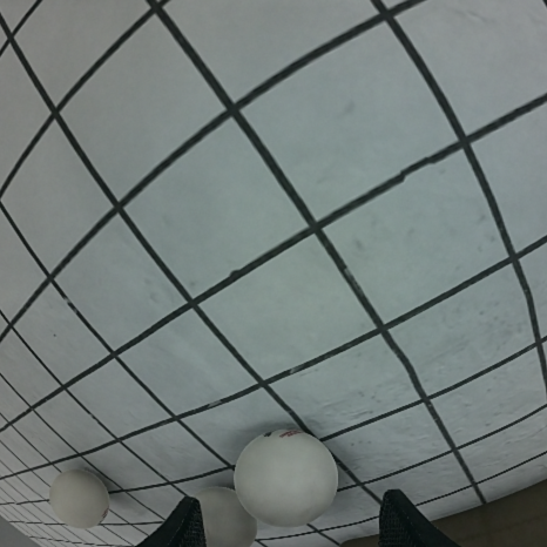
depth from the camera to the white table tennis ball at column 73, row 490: 15.5 centimetres
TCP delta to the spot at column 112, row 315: 6.6 centimetres left, 7.1 centimetres up, 1.9 centimetres forward
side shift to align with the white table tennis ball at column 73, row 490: 12.6 centimetres left
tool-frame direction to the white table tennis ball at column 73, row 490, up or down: down
